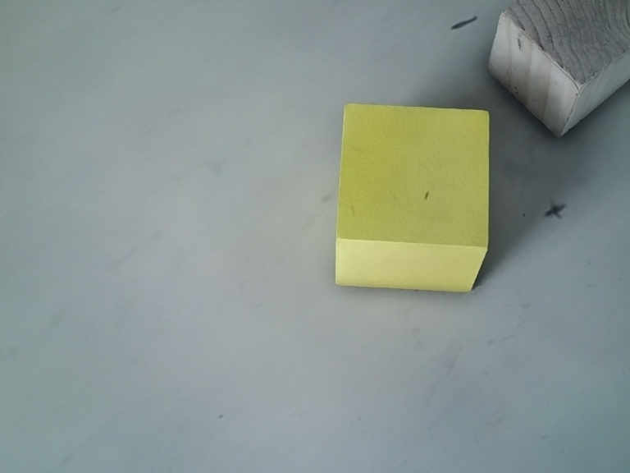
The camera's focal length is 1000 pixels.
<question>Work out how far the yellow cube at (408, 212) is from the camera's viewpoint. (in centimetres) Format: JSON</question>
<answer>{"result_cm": 39}</answer>
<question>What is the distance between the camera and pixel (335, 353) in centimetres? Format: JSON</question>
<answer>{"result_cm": 44}</answer>
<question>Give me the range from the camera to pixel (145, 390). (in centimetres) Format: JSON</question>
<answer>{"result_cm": 43}</answer>
